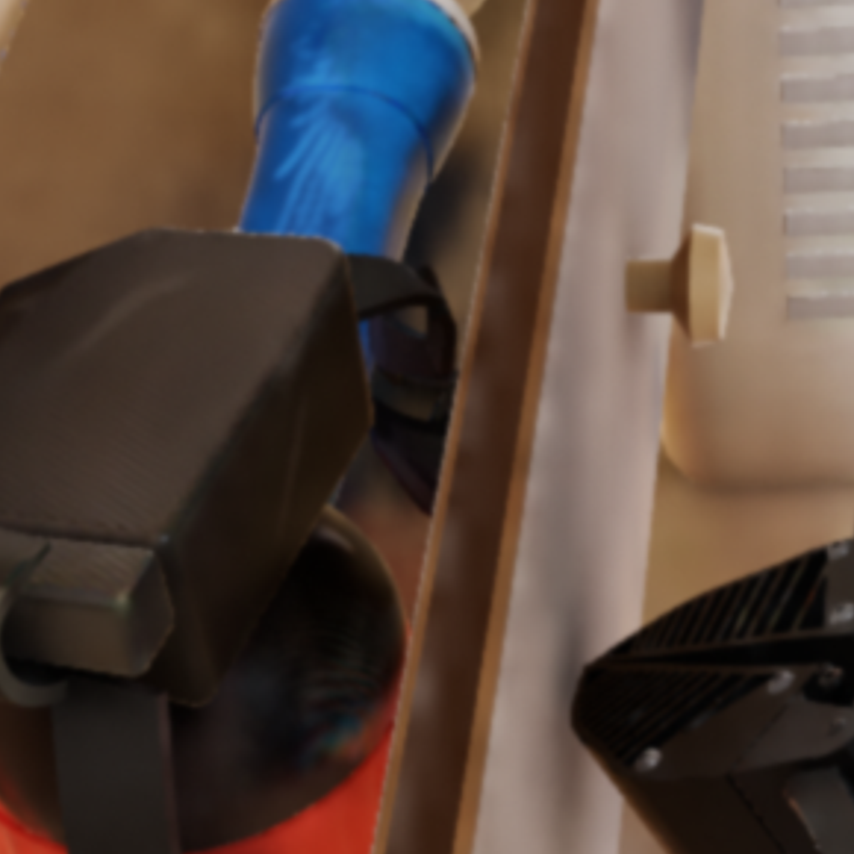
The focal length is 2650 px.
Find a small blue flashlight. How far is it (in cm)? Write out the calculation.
Location: (366, 63)
Edge pixels: (253, 86), (462, 124)
Span in the image = sqrt((462 - 253)^2 + (124 - 86)^2) = 212 px
Physical span ≈ 4.5 cm
Distance from the camera = focal length * physical span / span in the image = 2650 * 4.5 / 212 = 56.2 cm
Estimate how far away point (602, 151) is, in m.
0.43
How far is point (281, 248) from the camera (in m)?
0.42
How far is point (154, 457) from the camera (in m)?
0.39
